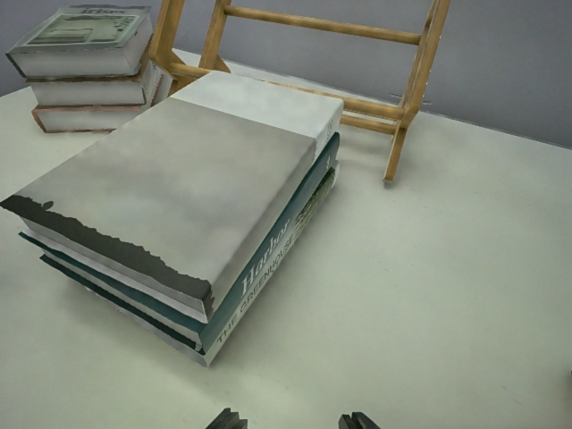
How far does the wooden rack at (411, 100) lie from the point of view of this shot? 34.3cm.
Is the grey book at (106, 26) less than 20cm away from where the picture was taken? No.
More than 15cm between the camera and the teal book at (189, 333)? Yes.
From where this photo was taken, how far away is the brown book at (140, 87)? 44.4cm.
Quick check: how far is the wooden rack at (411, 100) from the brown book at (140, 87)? 36.8cm.
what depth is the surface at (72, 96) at 44.1cm.
